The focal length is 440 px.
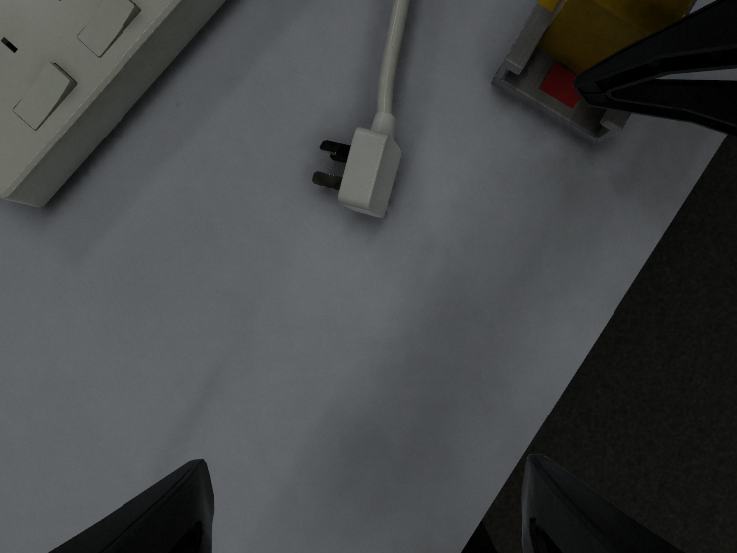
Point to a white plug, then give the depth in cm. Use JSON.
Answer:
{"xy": [376, 162], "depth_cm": 19.6}

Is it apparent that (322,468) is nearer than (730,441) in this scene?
Yes

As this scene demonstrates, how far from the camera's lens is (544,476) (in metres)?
0.080

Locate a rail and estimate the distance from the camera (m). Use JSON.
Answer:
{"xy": [560, 103], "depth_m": 0.226}

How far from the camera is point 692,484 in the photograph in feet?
2.715

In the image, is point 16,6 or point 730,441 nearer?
point 16,6

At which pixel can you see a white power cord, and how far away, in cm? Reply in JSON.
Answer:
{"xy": [392, 43], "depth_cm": 21.1}

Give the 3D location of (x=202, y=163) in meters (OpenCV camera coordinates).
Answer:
(-0.086, -0.058, 0.236)

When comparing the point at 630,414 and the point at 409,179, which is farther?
the point at 630,414

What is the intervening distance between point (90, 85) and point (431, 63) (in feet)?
0.538

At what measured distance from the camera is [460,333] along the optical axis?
0.233 meters

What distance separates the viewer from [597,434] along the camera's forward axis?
830mm

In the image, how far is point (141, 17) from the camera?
0.687 ft

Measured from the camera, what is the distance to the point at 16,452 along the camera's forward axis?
0.233 metres

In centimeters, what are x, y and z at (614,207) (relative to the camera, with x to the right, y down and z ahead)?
(13.1, -3.6, 23.4)

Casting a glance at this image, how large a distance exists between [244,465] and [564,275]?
0.657ft

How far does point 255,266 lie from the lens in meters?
0.235

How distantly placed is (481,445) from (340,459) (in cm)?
7.7

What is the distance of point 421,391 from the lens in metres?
0.233

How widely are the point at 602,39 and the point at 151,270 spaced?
242 mm
